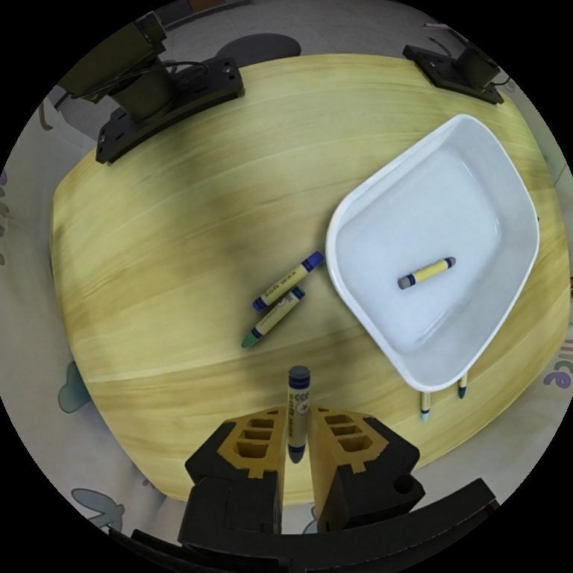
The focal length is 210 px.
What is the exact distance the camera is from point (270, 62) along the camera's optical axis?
15.8 cm

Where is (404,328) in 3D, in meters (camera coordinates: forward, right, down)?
(0.174, 0.110, 0.039)

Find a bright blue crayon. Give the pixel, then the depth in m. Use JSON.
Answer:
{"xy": [277, 287], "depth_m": 0.168}

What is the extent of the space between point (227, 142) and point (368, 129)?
0.468 feet

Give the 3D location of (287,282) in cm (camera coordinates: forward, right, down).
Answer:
(16.7, 0.1, -0.3)

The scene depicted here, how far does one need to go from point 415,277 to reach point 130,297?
0.281 metres

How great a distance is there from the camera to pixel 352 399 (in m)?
0.184

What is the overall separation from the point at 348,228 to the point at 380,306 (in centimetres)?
7.3

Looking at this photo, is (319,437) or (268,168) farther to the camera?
(268,168)

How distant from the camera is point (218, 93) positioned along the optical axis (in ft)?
0.474

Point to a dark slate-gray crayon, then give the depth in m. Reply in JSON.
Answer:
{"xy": [299, 388], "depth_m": 0.087}

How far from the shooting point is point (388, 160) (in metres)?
0.165

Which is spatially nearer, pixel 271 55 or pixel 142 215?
pixel 142 215

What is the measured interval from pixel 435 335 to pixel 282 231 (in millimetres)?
176

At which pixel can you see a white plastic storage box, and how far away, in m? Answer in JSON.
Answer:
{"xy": [471, 193], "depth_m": 0.159}

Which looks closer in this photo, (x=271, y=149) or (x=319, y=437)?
(x=319, y=437)

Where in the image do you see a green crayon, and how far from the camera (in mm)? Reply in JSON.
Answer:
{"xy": [298, 289], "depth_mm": 167}

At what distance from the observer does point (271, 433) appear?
0.064 meters

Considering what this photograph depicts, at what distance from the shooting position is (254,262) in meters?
0.177

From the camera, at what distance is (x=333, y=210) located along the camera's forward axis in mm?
172

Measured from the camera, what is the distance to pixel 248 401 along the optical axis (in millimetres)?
187
